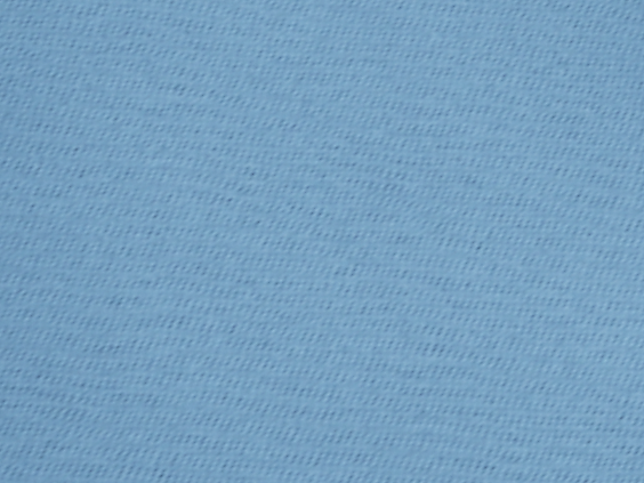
[INFO] distance from camera to the spot at (123,3): 608 mm
[INFO] true distance the spot at (214,304) to the spot at (427,130): 31 mm
[INFO] depth to the spot at (267,136): 599 mm
[INFO] the spot at (341,297) z distance from camera: 588 mm
[INFO] camera range to the spot at (80,129): 600 mm
[INFO] range the spot at (267,136) to the spot at (596,416): 48 mm
[INFO] d(the spot at (123,3), the spot at (80,129)): 17 mm
